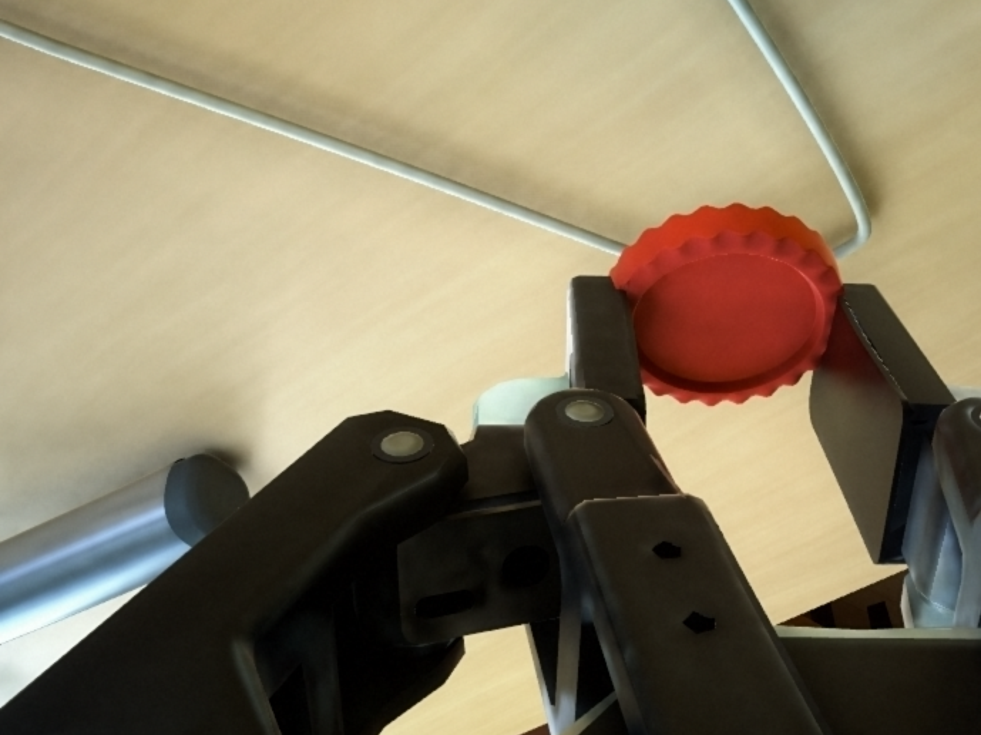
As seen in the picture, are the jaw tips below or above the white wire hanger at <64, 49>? below
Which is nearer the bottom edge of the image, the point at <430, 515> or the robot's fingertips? the point at <430, 515>
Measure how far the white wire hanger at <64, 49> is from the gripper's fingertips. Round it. around 0.10 metres
